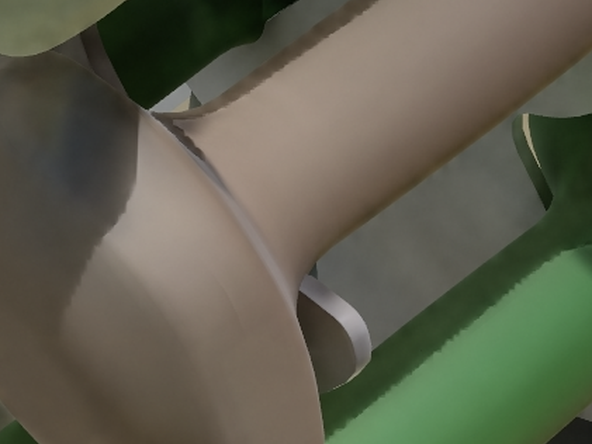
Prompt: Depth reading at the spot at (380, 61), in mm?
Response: Around 294 millimetres.

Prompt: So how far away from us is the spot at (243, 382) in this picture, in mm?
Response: Around 260 millimetres.

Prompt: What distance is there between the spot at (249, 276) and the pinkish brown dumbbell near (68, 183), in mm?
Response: Around 24 millimetres.

